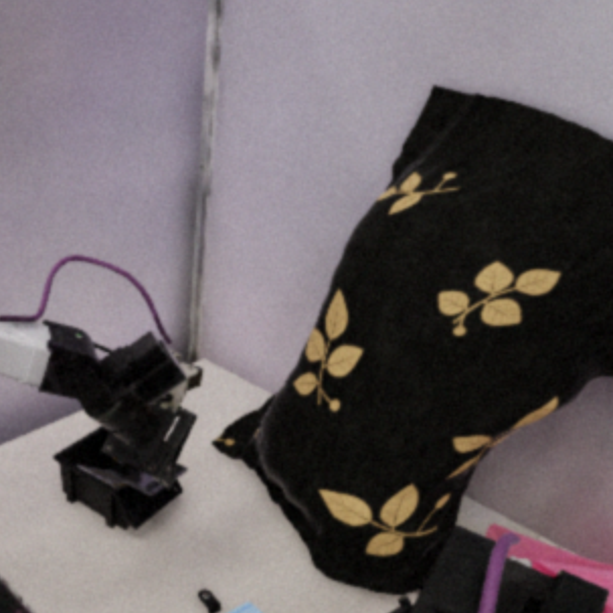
Input: Depth estimate for pixel [179, 276], please. Tell me briefly.
Output: 137.0 centimeters.
Input: From this vantage point, how far off is pixel [334, 399]? Answer in a sentence.
Output: Pixel [334, 399] sits about 93.8 centimeters away.
Input: Please identify which of pixel [316, 496] and pixel [399, 136] is nearest the camera. Tell me briefly.
Output: Pixel [316, 496], by the look of it.
Input: Pixel [316, 496] and pixel [41, 336]: distance? Tell me briefly.
Output: Around 48.5 centimeters, point to point.
Input: Compare the depth of pixel [51, 583] and pixel [41, 336]; which is closer to the camera? Answer in a sentence.
Output: Pixel [41, 336] is nearer.
